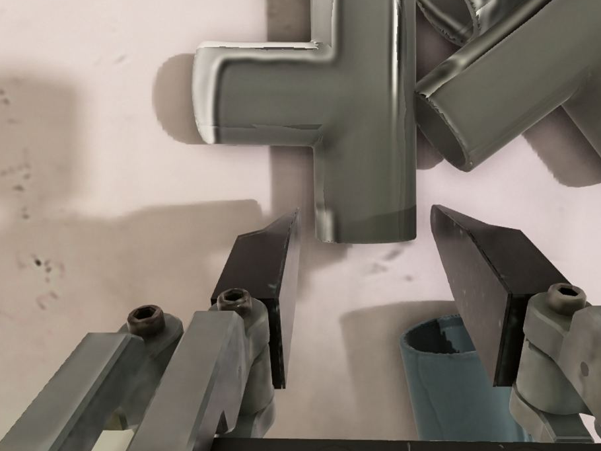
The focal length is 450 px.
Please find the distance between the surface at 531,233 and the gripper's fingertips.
Roughly 62 millimeters

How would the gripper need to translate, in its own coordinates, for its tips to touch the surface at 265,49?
Left: 30 millimeters, up: 46 millimeters, forward: 9 millimeters

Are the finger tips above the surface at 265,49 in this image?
No

